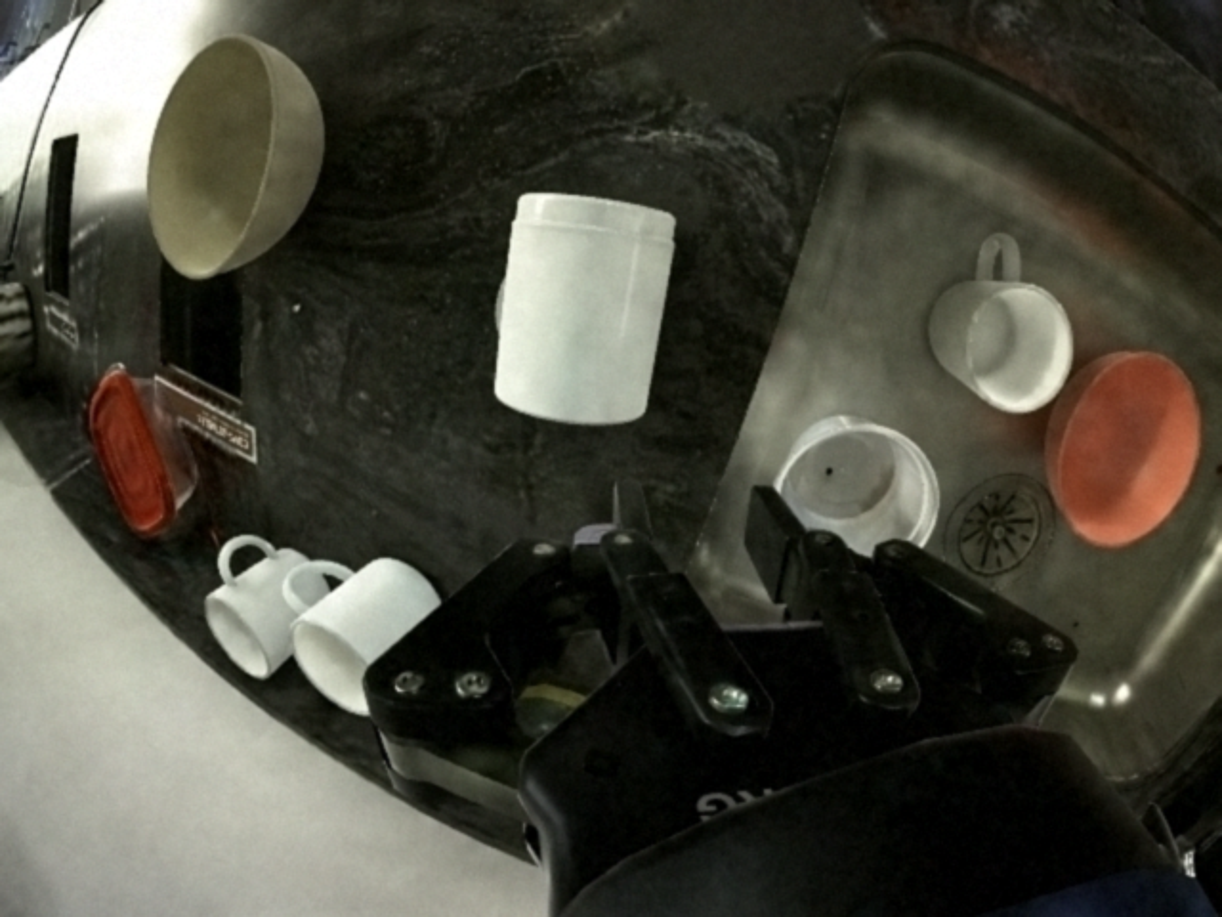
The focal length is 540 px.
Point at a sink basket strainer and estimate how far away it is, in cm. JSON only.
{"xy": [1005, 528], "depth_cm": 39.0}
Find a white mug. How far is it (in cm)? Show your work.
Position in the image: (573, 298)
Edges: (559, 421), (598, 198)
Span in the image = sqrt((598 - 559)^2 + (421 - 198)^2) = 226 px
Actual span ≈ 8.7 cm
Depth = focal length * actual span / span in the image = 540 * 8.7 / 226 = 20.8 cm
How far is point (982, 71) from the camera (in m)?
0.167
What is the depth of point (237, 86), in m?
0.232
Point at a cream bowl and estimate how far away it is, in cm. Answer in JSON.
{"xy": [205, 213], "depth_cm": 26.9}
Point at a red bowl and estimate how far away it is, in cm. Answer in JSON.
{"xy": [1117, 497], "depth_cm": 30.2}
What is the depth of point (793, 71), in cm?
19.3
